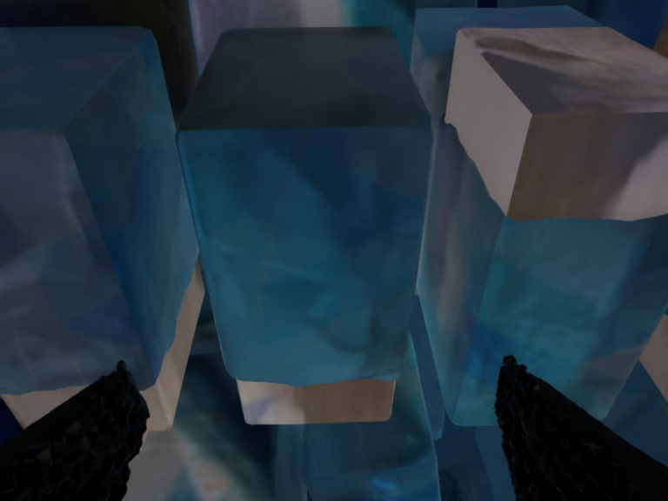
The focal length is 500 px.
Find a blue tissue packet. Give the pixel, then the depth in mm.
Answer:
(334,293), 158 mm

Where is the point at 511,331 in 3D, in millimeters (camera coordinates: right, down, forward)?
(61, 28, 173)

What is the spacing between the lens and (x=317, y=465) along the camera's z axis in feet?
0.77

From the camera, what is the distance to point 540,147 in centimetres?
13.4

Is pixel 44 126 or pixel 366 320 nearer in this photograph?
pixel 44 126

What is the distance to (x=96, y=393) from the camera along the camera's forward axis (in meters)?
0.09

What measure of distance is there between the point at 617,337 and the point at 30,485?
178 millimetres

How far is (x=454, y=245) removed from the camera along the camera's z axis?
0.632ft

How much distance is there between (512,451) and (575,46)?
141mm

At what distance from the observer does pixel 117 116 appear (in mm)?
152

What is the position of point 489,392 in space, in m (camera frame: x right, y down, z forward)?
(0.060, 0.055, 0.194)

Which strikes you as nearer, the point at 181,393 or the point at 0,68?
the point at 0,68

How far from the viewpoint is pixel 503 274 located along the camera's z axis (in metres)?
0.16

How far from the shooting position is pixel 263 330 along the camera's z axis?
167mm

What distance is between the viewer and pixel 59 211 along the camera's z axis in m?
0.14

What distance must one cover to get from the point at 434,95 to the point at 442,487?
1.040 ft

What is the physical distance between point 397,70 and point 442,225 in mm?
79
